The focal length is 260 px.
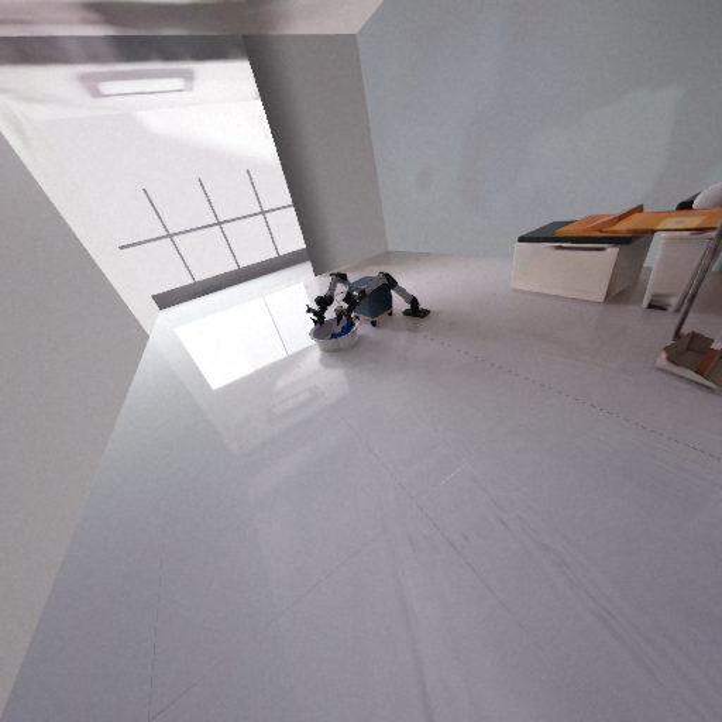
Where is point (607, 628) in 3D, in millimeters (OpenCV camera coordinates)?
(534, 580, 569)

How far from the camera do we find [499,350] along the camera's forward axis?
1472 mm

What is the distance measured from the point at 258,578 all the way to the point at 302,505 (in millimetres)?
230

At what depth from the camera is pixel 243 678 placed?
0.623 m

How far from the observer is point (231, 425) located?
142.7cm

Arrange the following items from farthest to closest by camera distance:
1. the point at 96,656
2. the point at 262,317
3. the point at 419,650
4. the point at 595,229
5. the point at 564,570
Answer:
the point at 262,317, the point at 595,229, the point at 96,656, the point at 564,570, the point at 419,650

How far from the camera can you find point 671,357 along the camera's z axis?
1151 millimetres

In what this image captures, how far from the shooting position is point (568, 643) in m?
0.563

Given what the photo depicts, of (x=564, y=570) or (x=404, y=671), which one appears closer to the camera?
(x=404, y=671)

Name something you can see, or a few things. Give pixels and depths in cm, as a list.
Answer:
- dustpan [678,350]: 115.1 cm
- flat carton [688,222]: 123.2 cm
- white box [564,271]: 174.2 cm
- black box lid [547,233]: 182.2 cm

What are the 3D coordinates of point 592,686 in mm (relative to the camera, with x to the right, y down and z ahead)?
(454, 636, 514)

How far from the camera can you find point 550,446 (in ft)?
3.085

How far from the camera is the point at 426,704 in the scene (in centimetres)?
53.7

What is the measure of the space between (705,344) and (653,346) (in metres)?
0.152

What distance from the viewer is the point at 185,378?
2.022 m

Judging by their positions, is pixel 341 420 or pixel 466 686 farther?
pixel 341 420

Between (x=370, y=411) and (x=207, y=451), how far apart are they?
82.4 cm

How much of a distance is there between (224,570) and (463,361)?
4.430ft
